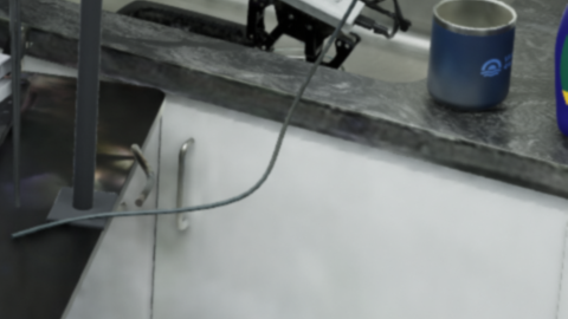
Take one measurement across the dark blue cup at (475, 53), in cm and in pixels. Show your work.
Real span ≈ 8.9 cm
Edges: (429, 49), (512, 57)
Apparent span = √((512 − 429)² + (57 − 49)²) = 83 px
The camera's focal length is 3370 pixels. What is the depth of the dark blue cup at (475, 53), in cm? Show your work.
Distance from the camera = focal length × real span ÷ apparent span = 3370 × 8.9 ÷ 83 = 361.4 cm
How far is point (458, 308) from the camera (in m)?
3.668
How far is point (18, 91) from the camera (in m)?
3.388
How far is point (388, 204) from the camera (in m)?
3.660
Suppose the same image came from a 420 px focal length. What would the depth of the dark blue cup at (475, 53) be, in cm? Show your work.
Distance from the camera = focal length × real span ÷ apparent span = 420 × 8.9 ÷ 83 = 45.0 cm
